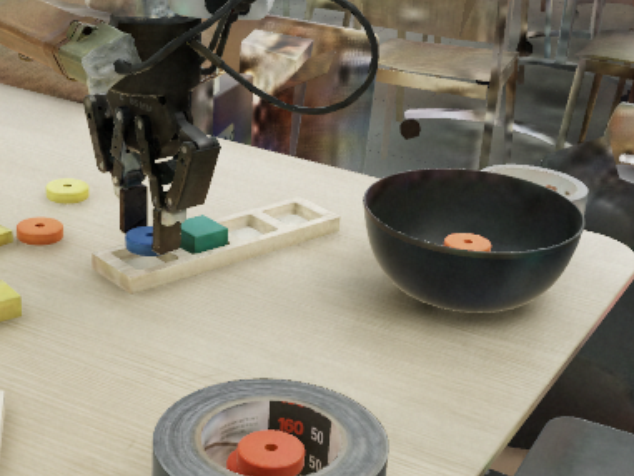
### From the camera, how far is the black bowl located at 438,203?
Roughly 39.0 inches

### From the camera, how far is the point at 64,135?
Roughly 47.2 inches

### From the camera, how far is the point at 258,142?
Roughly 65.0 inches

